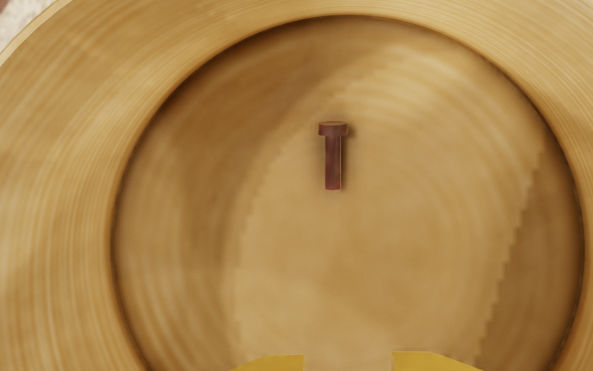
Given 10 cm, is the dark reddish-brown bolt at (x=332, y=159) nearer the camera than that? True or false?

false

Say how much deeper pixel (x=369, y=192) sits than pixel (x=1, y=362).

roughly 6.0 cm

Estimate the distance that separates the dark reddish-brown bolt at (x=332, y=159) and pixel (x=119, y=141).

roughly 5.7 cm

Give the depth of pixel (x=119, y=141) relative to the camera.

roughly 22.2 cm

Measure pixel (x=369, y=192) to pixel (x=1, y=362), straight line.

roughly 10.7 cm

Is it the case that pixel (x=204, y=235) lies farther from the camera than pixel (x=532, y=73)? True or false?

true

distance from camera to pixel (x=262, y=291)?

roughly 24.1 cm

